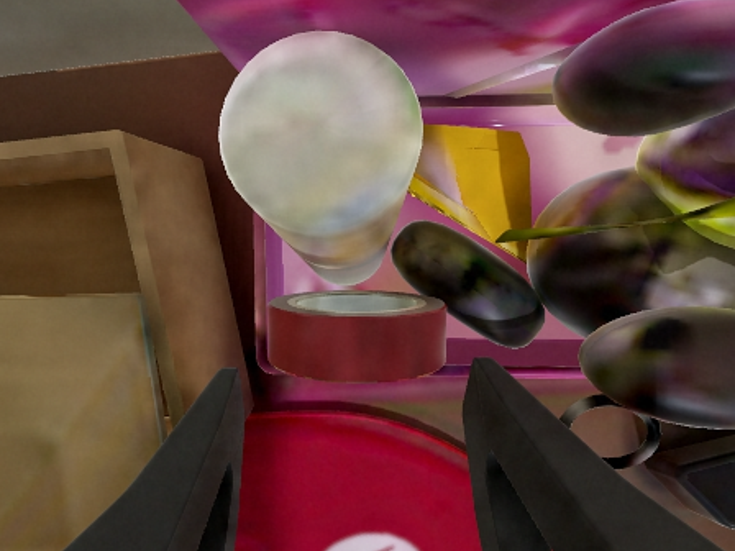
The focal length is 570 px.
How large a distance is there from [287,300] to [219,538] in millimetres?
52

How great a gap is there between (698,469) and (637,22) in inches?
4.52

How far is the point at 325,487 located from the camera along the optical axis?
0.495 feet

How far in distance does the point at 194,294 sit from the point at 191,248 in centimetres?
1.1

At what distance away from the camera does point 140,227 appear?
0.10 m

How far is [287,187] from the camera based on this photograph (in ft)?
0.17

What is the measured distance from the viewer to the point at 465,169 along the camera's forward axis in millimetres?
132

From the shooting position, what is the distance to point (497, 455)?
83mm

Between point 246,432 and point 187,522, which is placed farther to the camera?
point 246,432

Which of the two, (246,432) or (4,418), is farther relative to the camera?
(246,432)

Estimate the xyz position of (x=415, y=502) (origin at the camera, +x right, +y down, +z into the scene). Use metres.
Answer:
(0.012, 0.059, 0.152)

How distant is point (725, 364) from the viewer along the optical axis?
0.239ft

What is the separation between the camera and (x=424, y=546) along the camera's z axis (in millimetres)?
153

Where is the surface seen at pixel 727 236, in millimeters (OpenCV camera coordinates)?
(59, -6, 100)

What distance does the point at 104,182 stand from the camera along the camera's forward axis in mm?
141

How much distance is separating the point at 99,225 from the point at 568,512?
126 millimetres

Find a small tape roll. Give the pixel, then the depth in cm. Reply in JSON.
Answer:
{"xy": [305, 338], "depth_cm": 10.8}

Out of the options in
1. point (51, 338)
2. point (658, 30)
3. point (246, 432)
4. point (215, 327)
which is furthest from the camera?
point (246, 432)
